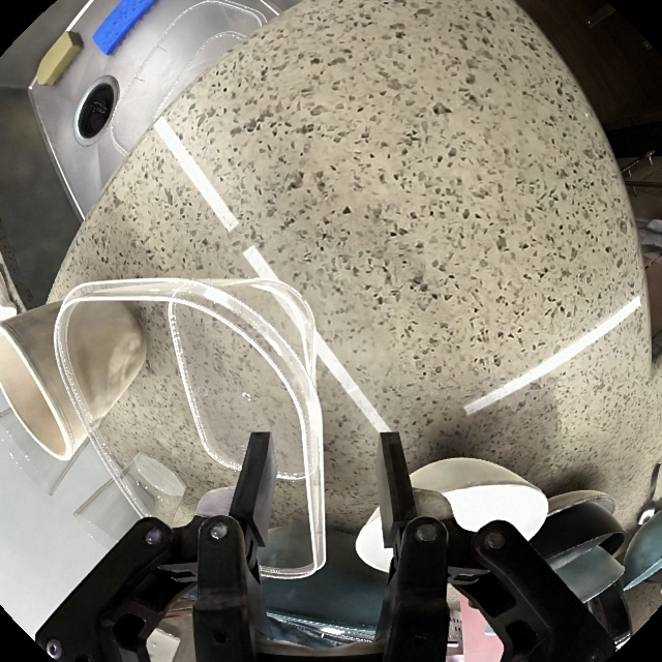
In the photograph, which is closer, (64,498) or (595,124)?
(595,124)

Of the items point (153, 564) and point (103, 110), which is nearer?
point (153, 564)

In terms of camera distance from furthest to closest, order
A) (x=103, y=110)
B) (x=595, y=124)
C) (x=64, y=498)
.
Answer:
(x=103, y=110)
(x=64, y=498)
(x=595, y=124)

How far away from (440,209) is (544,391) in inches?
5.38

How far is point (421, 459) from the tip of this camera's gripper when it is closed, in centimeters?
11.8

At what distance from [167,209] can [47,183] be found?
0.379m

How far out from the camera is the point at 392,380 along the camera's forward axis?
169 millimetres

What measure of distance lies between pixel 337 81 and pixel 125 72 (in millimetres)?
391

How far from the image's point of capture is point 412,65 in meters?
0.100

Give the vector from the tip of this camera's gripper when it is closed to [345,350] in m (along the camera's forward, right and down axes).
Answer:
(0.058, 0.011, -0.034)

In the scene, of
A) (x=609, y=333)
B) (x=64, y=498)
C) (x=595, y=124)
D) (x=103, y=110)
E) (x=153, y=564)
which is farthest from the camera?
(x=103, y=110)

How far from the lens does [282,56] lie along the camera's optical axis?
0.343ft

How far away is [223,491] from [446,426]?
0.148 m

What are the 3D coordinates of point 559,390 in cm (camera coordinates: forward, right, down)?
(15.7, 15.5, 4.0)

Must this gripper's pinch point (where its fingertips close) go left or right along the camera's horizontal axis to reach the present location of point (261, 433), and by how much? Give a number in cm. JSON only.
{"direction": "left", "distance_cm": 2.3}

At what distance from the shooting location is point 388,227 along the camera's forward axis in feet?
0.446

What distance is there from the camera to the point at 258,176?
133 mm

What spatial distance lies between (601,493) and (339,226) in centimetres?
31.3

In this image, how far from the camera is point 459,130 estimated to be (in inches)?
4.37

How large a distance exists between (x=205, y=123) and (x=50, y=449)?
0.718 feet

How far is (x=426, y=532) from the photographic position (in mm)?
60

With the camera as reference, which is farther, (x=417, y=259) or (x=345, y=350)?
(x=345, y=350)

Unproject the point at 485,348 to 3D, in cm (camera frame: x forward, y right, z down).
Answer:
(15.3, 8.8, 1.0)

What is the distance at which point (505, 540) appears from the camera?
0.054 m

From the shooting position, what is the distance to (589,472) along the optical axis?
184mm

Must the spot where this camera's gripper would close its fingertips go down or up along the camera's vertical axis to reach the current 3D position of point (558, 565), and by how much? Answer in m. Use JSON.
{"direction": "down", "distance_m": 0.129}

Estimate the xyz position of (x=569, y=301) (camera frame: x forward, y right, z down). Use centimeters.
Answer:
(13.4, 14.0, -1.7)
